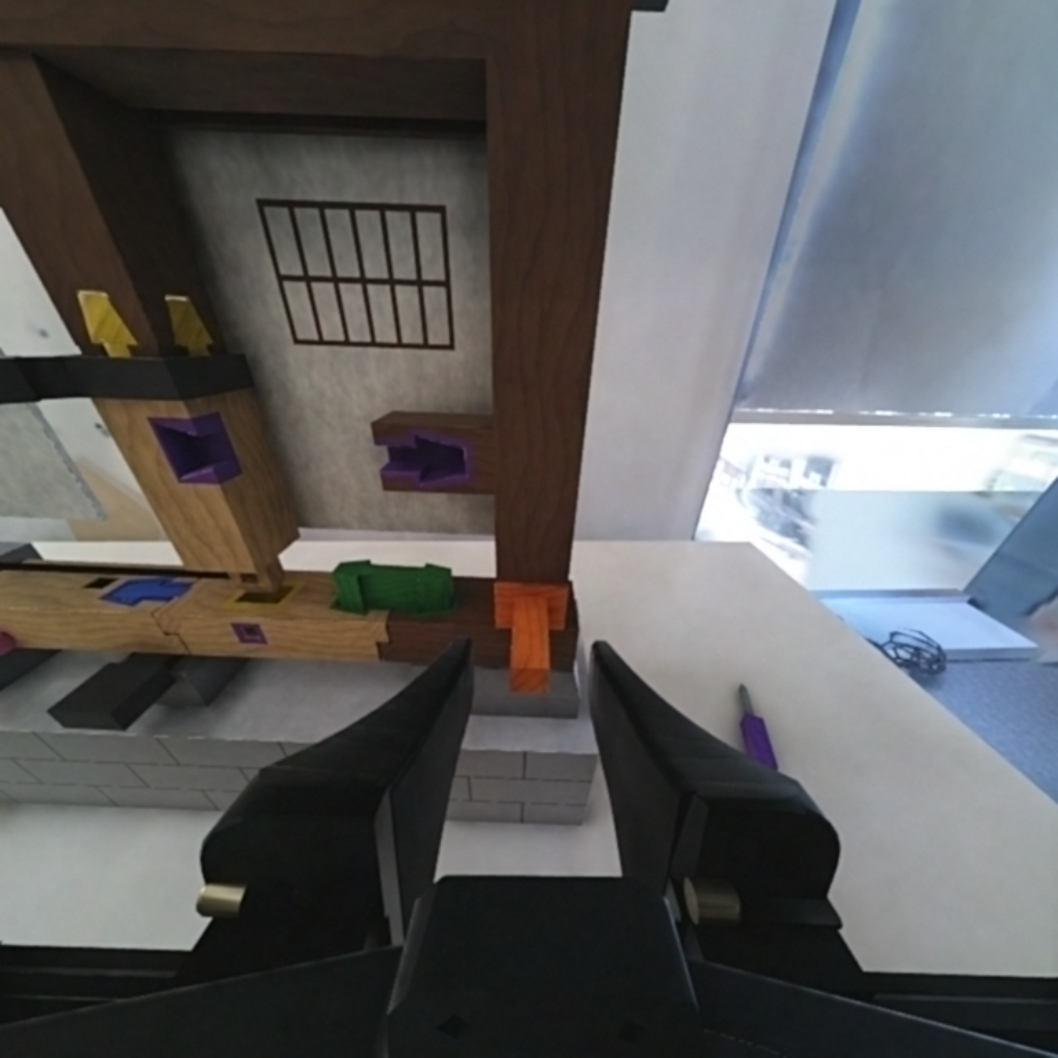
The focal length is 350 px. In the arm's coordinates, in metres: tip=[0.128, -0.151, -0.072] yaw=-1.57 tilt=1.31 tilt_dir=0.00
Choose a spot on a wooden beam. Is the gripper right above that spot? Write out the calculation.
Wooden beam: pixel (307, 616)
Going straight down, the gripper lands at: (531, 680)
Gap right in the image ≈ -0.101 m
Gap up in the image ≈ 0.033 m
Image right, in the arm's axes = (cos(yaw), sin(yaw)) = (cos(-1.57), sin(-1.57)) = (0.001, -1.000)
Image up, in the arm's axes = (-sin(yaw), cos(yaw)) = (1.000, 0.001)
Move = gap right · image right + gap up · image up = -0.101 · (0.001, -1.000) + 0.033 · (1.000, 0.001) = (0.033, 0.101) m
New position = tip + move = (0.128, -0.151) + (0.033, 0.101) = (0.161, -0.050) m
Distance to move = √(0.033² + 0.101²) = 0.106 m
Lined up (within 0.02 m)? 0.106 ≥ 0.02, so no
